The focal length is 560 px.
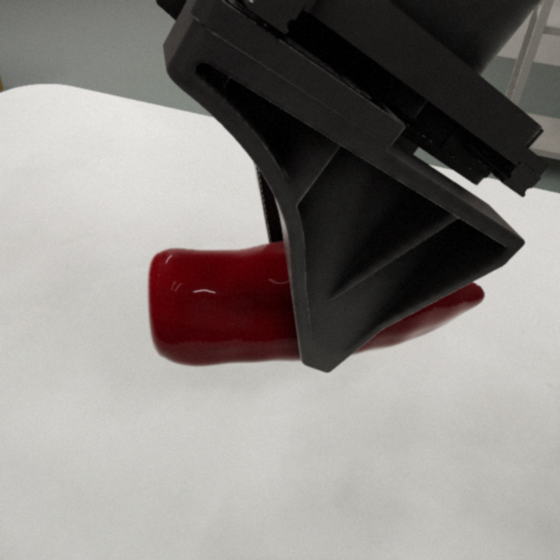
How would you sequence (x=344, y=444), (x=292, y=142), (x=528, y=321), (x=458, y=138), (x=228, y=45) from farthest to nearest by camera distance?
(x=528, y=321), (x=344, y=444), (x=458, y=138), (x=292, y=142), (x=228, y=45)

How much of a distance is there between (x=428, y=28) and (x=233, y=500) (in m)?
0.17

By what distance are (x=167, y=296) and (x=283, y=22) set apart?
97 mm

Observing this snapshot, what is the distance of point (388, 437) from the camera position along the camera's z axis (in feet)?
0.76

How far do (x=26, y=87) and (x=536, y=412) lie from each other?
1.634 feet

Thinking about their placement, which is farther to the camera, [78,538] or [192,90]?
[78,538]

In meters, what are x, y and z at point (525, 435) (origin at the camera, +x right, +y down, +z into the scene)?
(0.104, 0.066, 0.238)

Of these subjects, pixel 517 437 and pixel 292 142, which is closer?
pixel 292 142

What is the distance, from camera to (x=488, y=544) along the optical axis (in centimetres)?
19.8

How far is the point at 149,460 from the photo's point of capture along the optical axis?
21.5 centimetres

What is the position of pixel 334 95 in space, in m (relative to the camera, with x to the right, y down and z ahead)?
(0.011, -0.037, 0.112)

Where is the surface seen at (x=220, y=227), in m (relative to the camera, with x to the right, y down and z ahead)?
(-0.037, -0.033, 0.351)

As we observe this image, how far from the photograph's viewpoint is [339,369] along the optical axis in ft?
0.86

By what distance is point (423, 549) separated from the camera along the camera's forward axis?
0.20 meters

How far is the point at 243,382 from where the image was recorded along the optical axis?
9.84 inches

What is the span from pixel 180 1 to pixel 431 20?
0.241 feet

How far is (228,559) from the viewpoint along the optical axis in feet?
0.61

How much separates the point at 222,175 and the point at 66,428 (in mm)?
231

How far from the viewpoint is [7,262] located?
1.006 ft

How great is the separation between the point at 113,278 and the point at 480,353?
0.637 ft

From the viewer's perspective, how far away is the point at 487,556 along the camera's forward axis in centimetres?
19.5

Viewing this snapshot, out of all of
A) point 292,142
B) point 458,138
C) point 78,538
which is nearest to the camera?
point 292,142

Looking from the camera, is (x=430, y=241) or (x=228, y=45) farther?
(x=430, y=241)
